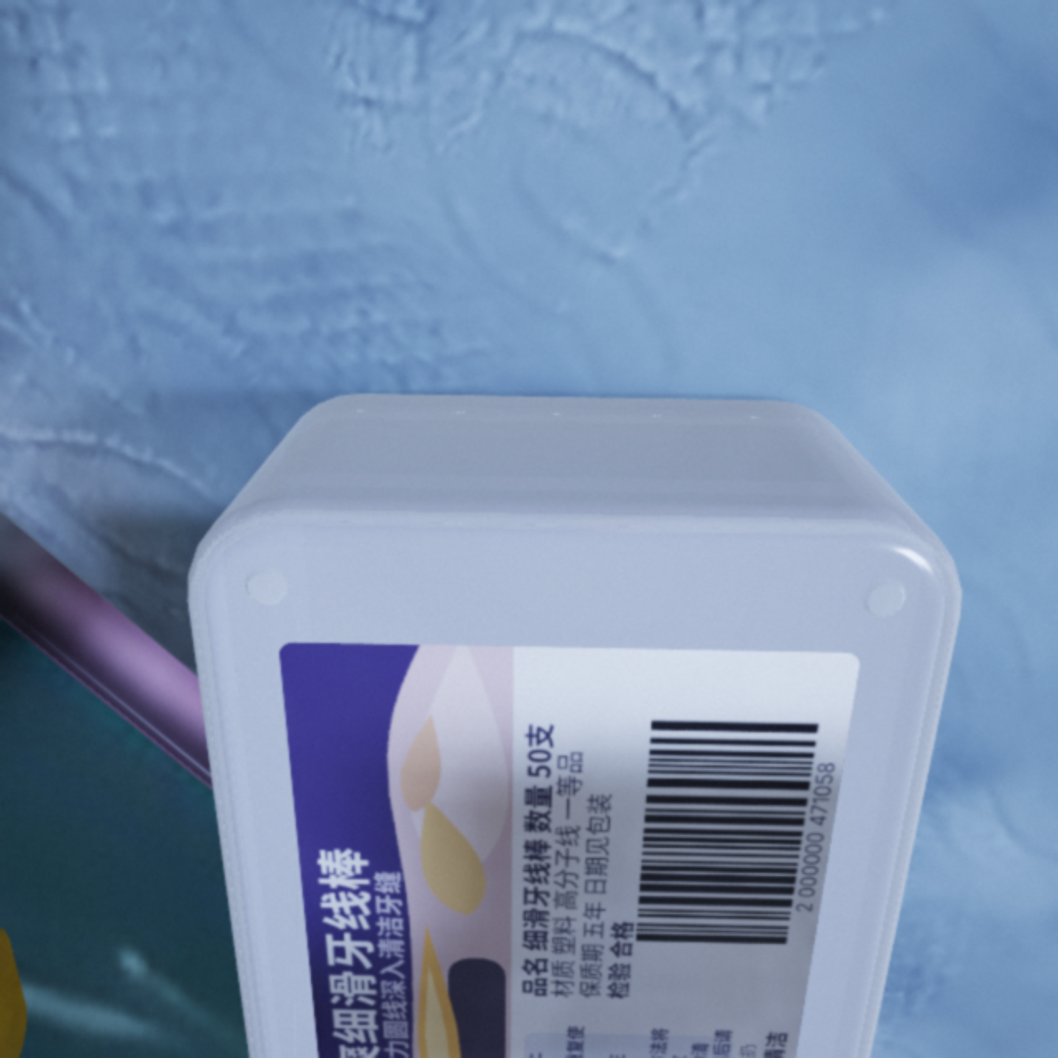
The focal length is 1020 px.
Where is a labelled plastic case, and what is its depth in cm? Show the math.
Pixel: (544, 858)
Opposite edges: (204, 725), (937, 725)
Size in pixels = 937 - 204 = 733 px
True size ≈ 5.9 cm
Distance = focal length × true size / size in pixels = 1020 × 5.9 / 733 = 8.2 cm
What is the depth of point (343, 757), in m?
0.083
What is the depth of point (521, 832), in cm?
8.5
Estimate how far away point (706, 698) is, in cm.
8.0
